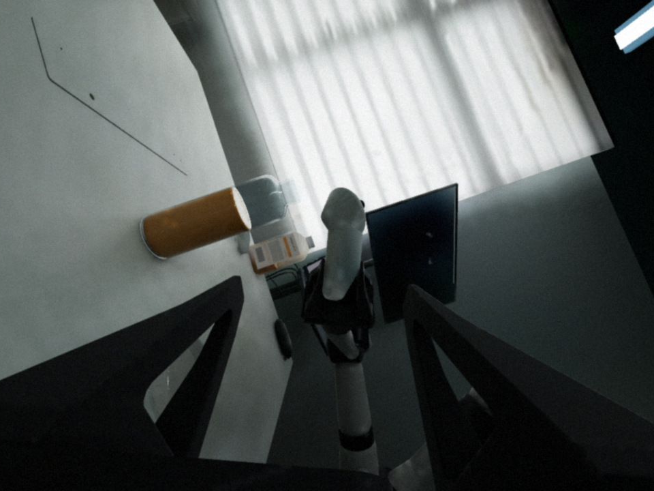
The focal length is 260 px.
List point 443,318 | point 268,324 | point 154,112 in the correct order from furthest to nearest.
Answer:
point 268,324, point 154,112, point 443,318

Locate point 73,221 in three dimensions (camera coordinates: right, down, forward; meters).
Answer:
(-0.240, -0.022, 0.240)

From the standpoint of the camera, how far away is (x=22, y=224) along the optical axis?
19.4 cm

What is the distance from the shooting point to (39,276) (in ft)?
0.635

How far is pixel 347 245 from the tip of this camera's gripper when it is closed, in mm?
183

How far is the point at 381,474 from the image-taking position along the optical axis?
49.2cm

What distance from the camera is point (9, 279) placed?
174mm

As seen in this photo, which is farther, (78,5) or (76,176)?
(78,5)

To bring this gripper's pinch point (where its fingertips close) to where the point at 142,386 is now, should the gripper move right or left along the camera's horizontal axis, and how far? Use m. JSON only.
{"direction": "left", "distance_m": 0.039}

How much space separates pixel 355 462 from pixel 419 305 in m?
0.506

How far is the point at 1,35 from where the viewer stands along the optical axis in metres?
0.230

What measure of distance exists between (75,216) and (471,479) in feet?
1.118

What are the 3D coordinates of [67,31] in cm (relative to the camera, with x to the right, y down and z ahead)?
(-33.4, -27.4, 32.6)

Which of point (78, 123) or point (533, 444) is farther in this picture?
point (78, 123)

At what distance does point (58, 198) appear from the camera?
233mm

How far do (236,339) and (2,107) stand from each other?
0.450 m

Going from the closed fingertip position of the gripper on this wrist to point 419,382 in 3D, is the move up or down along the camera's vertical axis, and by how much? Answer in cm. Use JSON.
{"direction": "down", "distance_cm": 2.9}

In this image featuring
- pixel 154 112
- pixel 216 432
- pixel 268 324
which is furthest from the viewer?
pixel 268 324

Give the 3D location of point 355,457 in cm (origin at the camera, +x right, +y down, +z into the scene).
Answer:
(4.8, 36.8, 46.1)

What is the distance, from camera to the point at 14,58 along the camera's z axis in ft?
0.774

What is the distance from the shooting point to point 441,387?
3.66 inches

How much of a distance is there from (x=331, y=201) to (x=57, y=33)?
0.387 metres

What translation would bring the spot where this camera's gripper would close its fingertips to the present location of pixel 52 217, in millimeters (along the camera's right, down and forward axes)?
(-237, -45, 103)

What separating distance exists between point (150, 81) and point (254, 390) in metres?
0.676

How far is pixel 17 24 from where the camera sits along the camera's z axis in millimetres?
252

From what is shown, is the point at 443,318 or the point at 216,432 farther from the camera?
the point at 216,432

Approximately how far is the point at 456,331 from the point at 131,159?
0.461m
